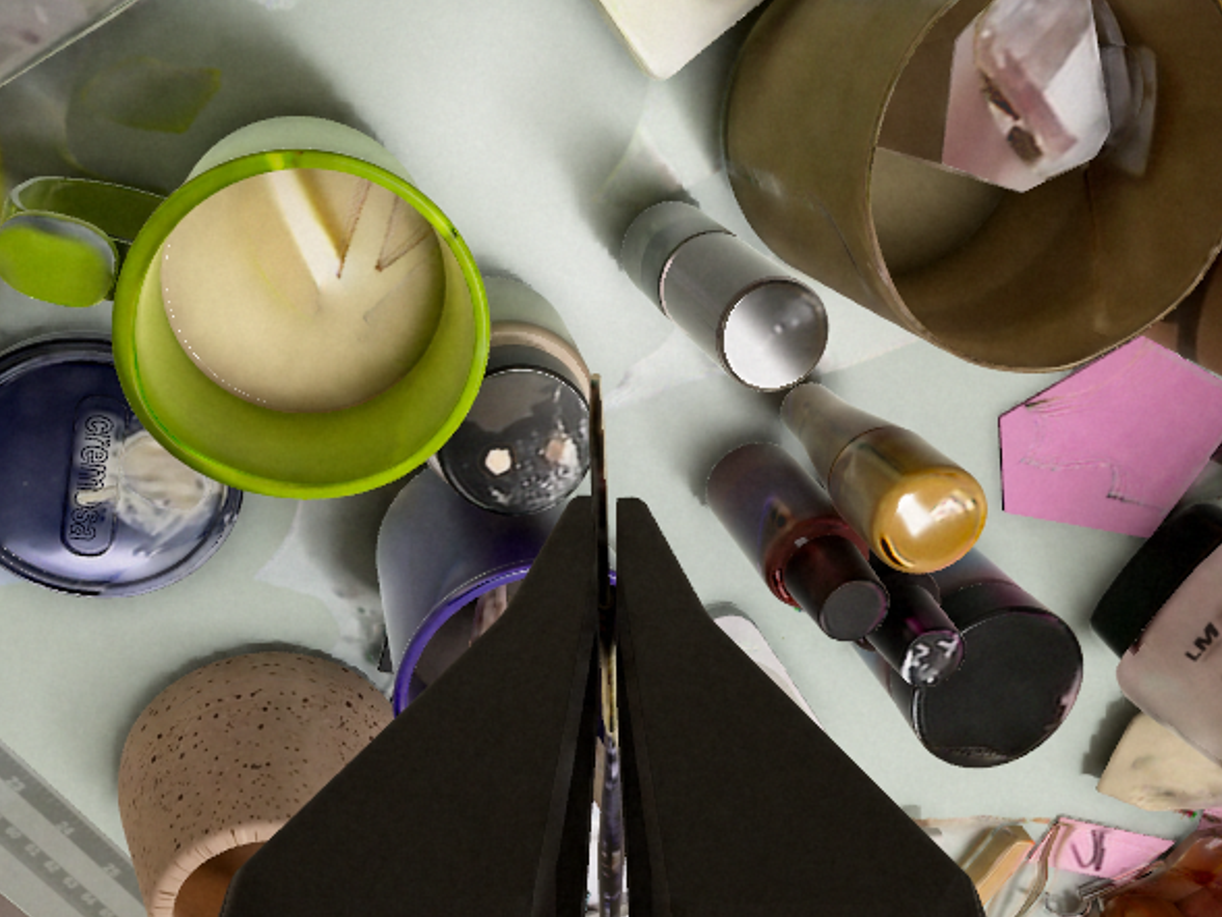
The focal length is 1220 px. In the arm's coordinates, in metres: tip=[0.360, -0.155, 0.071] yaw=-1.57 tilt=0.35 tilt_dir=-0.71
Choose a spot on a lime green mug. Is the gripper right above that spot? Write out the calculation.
Lime green mug: at (270, 318)
Going straight down, the gripper lands at: (456, 230)
Offset right in the image ≈ -0.048 m
Offset up in the image ≈ -0.033 m
Image right, in the arm's axes = (cos(yaw), sin(yaw)) = (cos(-1.57), sin(-1.57)) = (0.001, -1.000)
Image up, in the arm's axes = (-sin(yaw), cos(yaw)) = (1.000, 0.001)
Move = offset right × image right + offset up × image up = -0.048 × (0.001, -1.000) + (-0.033) × (1.000, 0.001) = (-0.033, 0.048) m
New position = tip + move = (0.360, -0.155) + (-0.033, 0.048) = (0.327, -0.107) m
Length of the move = √((-0.033)² + 0.048²) = 0.058 m
Lined up (within 0.02 m)? 0.058 ≥ 0.02, so no
